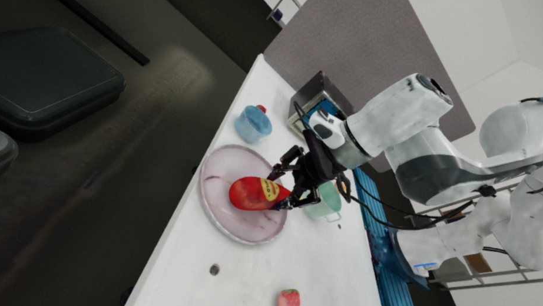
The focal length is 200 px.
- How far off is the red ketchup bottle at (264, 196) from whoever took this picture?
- 45.7 centimeters
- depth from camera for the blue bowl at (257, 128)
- 70.9 centimeters
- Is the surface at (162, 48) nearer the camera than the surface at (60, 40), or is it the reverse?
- the surface at (60, 40)
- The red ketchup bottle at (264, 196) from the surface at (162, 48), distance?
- 151.9 centimeters
